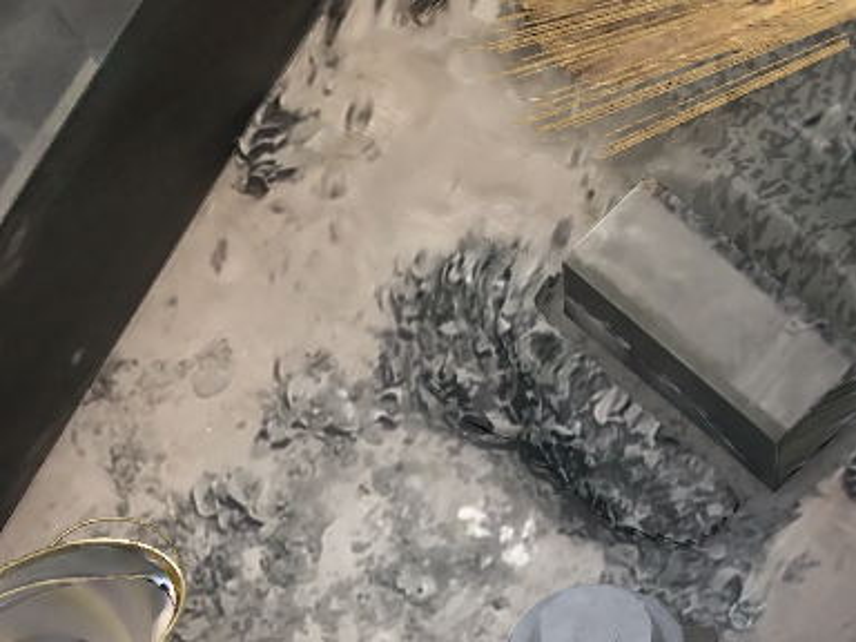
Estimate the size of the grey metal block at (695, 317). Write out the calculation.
Physical size ≈ 21.2 cm
Opposite edges: (592, 229), (835, 436)
Apparent size = √((835 - 592)² + (436 - 229)²) = 319 px
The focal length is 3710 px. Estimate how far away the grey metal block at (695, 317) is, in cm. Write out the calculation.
Distance from the camera = focal length × physical size / apparent size = 3710 × 21.2 / 319 = 246.6 cm
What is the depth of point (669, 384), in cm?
248.4
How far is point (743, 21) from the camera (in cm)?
261.7
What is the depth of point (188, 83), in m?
2.466
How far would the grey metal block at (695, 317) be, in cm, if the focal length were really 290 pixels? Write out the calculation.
Distance from the camera = focal length × physical size / apparent size = 290 × 21.2 / 319 = 19.3 cm
